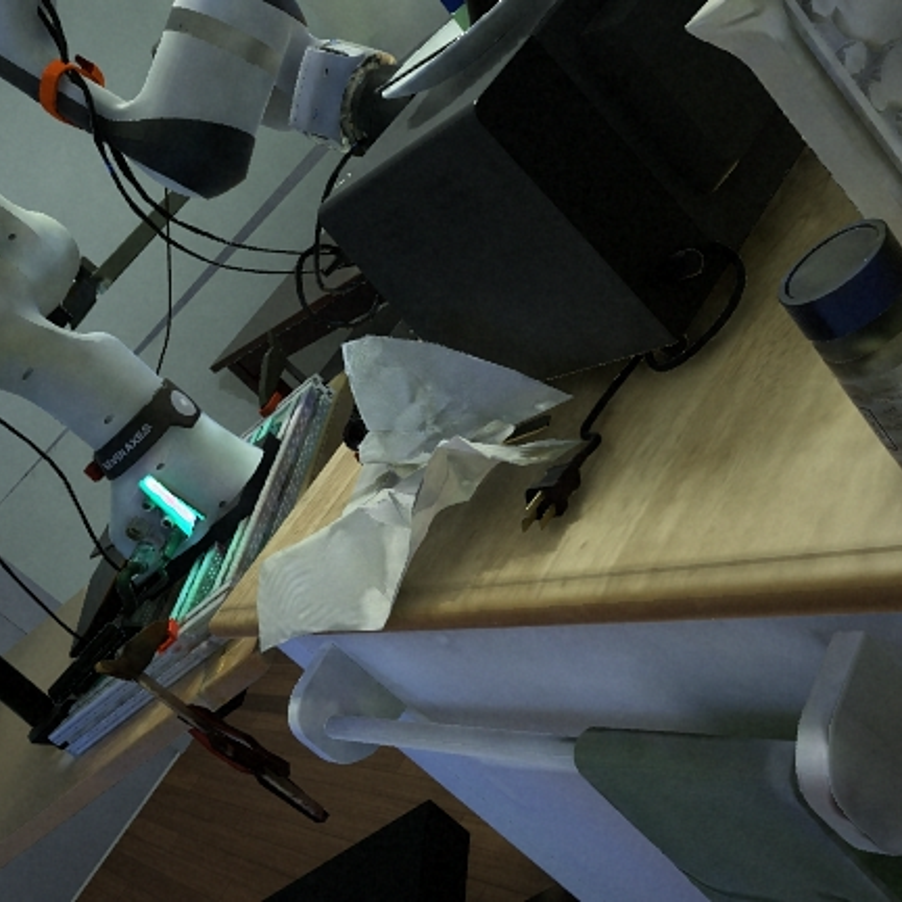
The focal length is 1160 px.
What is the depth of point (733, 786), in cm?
56.9
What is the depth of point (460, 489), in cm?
78.0
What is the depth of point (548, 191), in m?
0.66
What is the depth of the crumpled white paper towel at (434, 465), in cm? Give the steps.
Real size ≈ 19.5 cm
Endpoints: (372, 630), (475, 357)
Apparent size = √((475 - 372)² + (630 - 357)²) = 292 px
Distance = focal length · real size / apparent size = 1160 · 19.5 / 292 = 77.5 cm
